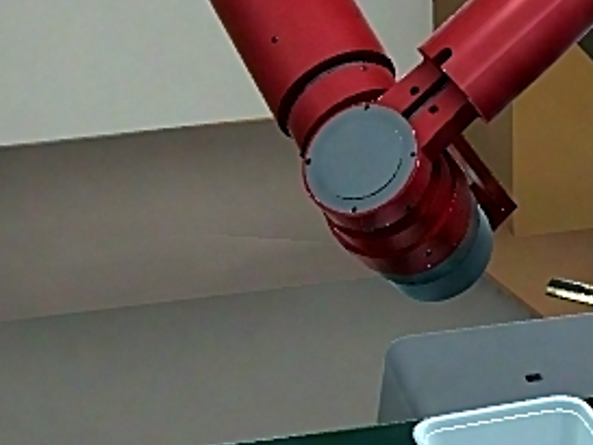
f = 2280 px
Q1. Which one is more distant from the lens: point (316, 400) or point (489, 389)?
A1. Point (316, 400).

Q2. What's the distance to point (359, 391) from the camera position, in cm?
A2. Roughly 329 cm.

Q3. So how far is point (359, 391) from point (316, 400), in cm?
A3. Roughly 7 cm.

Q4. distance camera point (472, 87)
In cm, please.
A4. Roughly 137 cm.

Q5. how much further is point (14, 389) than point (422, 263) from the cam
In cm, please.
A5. Roughly 192 cm.

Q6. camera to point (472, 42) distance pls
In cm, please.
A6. Roughly 137 cm.

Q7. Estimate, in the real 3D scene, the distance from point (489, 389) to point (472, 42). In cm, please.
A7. Roughly 99 cm.

